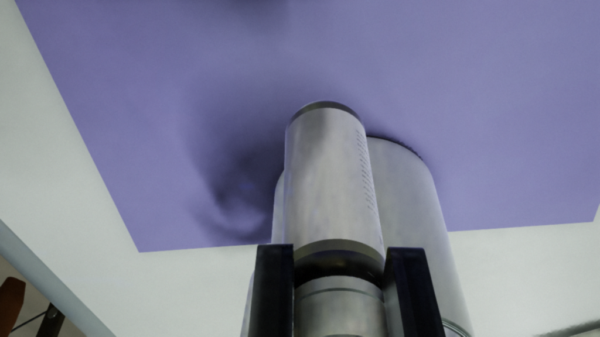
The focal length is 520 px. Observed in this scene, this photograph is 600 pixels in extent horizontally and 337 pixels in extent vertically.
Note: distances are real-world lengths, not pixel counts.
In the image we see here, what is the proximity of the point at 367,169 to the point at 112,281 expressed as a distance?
25.3 cm

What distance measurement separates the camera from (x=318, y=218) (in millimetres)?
115

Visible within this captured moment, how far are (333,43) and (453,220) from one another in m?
0.130

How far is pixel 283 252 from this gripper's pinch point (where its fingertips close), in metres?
0.016

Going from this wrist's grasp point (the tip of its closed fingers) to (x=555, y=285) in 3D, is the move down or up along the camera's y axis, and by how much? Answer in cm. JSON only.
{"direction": "down", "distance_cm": 5.3}

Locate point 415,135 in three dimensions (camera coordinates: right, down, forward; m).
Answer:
(0.056, -0.016, 0.249)

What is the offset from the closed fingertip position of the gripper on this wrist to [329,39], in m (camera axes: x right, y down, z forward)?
(0.004, -0.077, 0.109)

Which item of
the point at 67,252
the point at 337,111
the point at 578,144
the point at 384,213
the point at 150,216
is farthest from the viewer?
the point at 67,252

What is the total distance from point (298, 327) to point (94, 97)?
17.8cm

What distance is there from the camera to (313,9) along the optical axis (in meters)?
0.208

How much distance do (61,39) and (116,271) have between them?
0.532 ft

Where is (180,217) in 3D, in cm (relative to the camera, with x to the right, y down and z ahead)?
(-6.7, 2.7, 28.8)

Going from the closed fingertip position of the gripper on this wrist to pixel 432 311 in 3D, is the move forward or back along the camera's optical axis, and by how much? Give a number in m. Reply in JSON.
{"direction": "back", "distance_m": 0.018}

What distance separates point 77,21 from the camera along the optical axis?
0.697 ft

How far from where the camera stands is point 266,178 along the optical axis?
0.269 m

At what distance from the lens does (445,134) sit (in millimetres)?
249

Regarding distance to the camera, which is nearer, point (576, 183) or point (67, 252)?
point (576, 183)

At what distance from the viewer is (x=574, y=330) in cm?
36.4

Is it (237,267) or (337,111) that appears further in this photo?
(237,267)

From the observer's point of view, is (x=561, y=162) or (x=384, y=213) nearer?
(x=384, y=213)

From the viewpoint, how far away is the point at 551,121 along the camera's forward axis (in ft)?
0.796

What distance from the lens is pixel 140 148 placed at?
10.08 inches

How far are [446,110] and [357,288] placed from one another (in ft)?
0.513

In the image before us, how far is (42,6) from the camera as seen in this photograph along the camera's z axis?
20.8 centimetres

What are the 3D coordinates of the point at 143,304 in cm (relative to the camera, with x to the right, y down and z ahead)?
(-10.6, 9.2, 35.0)

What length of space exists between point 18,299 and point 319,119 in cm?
42.0

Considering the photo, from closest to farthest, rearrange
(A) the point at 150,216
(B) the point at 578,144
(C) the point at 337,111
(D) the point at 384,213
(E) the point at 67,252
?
(C) the point at 337,111
(D) the point at 384,213
(B) the point at 578,144
(A) the point at 150,216
(E) the point at 67,252
